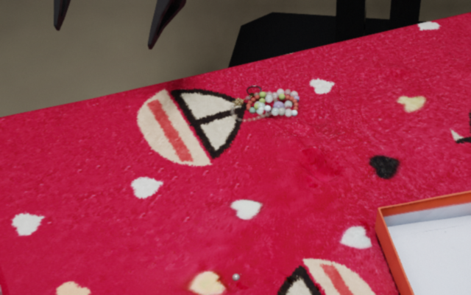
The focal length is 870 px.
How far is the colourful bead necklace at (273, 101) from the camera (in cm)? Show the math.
Physical span: about 5.8 cm
Opposite edges: (249, 100), (297, 103)
Apparent span = sqrt((297 - 249)^2 + (103 - 100)^2) = 48 px
Depth = focal length * physical span / apparent span = 870 * 5.8 / 48 = 105.1 cm
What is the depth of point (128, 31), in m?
2.38
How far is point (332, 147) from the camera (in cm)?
97.5
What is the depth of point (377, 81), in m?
1.06
